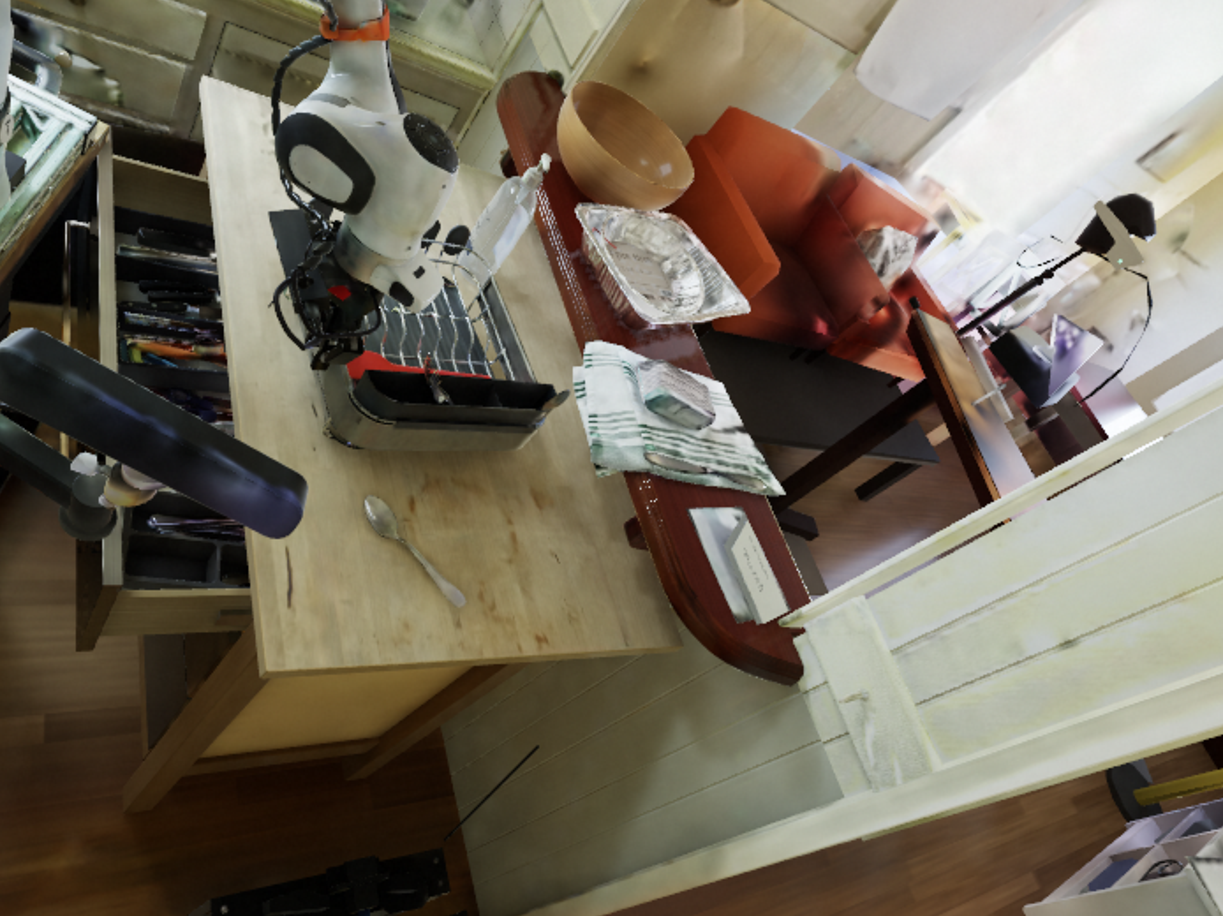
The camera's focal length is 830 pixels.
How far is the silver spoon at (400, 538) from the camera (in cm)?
111.6
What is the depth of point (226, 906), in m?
1.357
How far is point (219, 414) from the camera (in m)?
1.294
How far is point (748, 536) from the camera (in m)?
1.289
